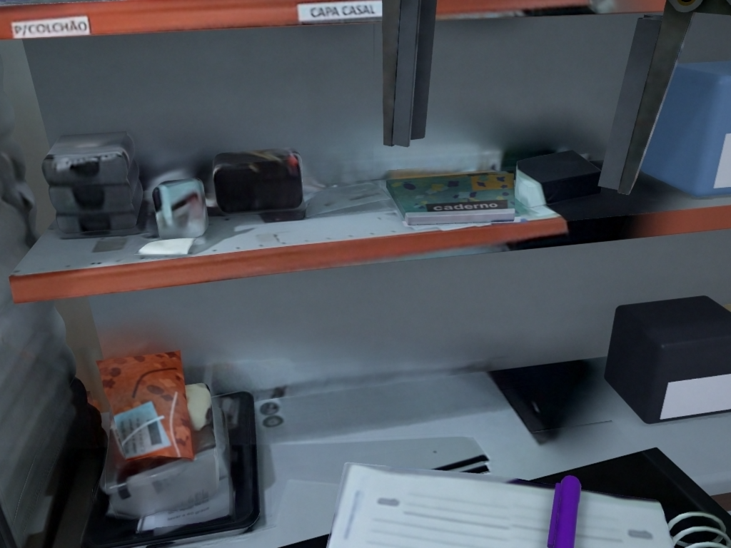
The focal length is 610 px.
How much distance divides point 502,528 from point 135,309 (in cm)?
113.5

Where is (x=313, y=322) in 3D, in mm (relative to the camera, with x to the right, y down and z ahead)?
(-117, 108, 1363)

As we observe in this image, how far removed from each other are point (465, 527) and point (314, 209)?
32.85 inches

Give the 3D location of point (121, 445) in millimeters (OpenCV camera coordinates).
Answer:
(-426, 300, 1067)

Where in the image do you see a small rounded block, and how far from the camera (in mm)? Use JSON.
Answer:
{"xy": [175, 218], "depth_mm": 941}

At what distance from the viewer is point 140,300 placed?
1257 millimetres

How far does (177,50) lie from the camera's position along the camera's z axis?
105.7cm

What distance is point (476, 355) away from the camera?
1498mm

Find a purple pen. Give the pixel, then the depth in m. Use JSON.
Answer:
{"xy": [563, 527], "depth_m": 0.253}

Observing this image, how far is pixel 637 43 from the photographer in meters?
0.212

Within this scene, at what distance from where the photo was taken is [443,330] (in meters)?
1.444

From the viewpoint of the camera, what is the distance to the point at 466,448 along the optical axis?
1243 millimetres

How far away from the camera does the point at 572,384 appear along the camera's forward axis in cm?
143.0

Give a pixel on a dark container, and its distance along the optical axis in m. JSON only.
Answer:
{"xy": [253, 175], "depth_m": 1.023}

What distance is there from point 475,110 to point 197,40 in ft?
1.769

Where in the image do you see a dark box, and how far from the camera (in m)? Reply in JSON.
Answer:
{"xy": [562, 171], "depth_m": 1.102}

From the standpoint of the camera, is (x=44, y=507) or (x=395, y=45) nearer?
(x=395, y=45)

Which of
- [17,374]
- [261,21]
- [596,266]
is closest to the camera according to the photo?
[261,21]

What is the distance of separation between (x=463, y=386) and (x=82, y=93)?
0.999 m

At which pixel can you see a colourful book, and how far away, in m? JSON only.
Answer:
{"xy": [470, 197], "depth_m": 1.061}

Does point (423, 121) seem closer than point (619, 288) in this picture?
Yes

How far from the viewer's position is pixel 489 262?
1.382m

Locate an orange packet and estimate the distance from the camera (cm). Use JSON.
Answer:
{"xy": [150, 404], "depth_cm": 106.6}
